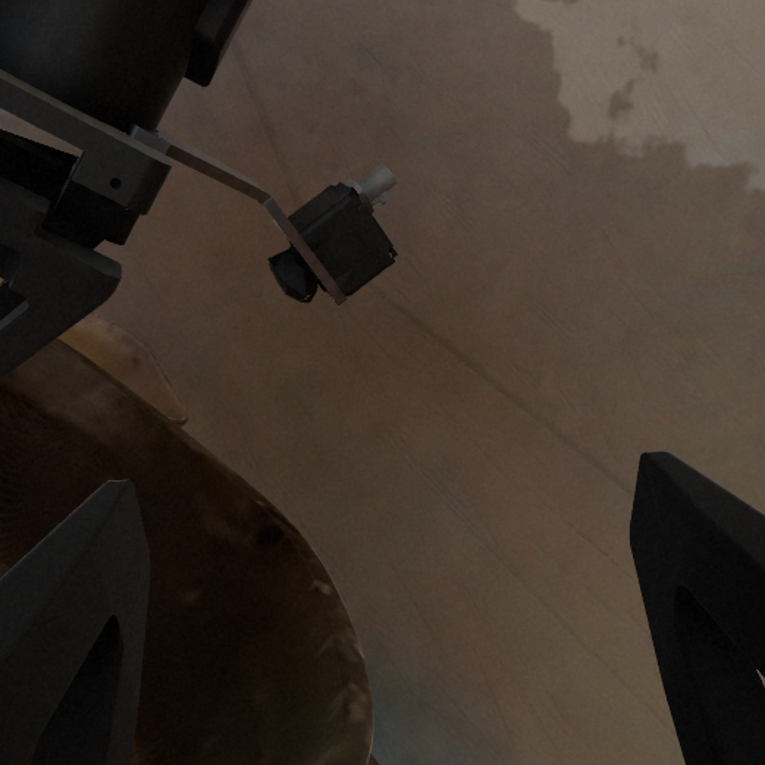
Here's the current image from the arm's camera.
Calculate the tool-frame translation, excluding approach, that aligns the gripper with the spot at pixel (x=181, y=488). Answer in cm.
left 6.9; down 18.8
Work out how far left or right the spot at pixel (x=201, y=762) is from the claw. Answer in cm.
left 4.9
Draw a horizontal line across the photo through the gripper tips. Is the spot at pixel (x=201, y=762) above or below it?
below
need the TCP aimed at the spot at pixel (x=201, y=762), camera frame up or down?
down
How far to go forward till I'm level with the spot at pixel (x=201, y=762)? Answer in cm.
9.6
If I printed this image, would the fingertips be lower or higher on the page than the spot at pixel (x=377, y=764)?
higher
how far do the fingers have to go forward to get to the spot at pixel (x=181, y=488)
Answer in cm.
20.6
